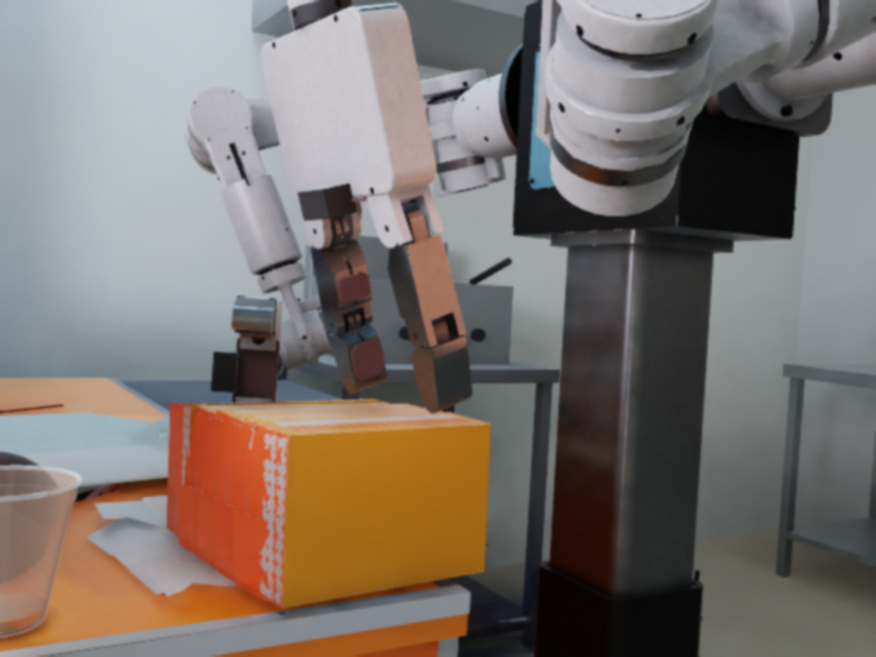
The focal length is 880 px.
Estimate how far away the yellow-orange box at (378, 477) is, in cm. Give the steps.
Actual size ≈ 12.4 cm
Edges: (372, 416), (390, 588)
Size in pixels = √((390 - 372)² + (588 - 416)²) = 173 px
Depth = focal length × actual size / size in pixels = 880 × 12.4 / 173 = 63.1 cm
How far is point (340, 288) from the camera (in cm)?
71.8
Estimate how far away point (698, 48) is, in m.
0.49
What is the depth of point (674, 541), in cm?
97.8
